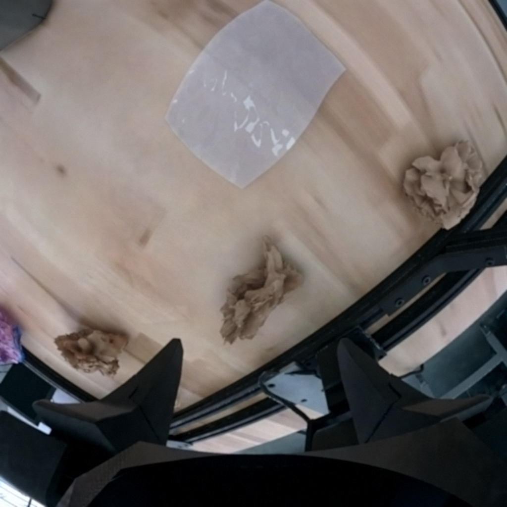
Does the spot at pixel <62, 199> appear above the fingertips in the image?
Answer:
Yes
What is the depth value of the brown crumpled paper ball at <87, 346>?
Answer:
7.9in
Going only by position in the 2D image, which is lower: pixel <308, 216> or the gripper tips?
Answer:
The gripper tips
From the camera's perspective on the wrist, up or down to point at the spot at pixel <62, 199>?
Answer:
Up
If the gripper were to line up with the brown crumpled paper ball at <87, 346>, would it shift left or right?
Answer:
Left
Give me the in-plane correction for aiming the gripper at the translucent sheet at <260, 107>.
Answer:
0.0in to the left, then 4.8in up
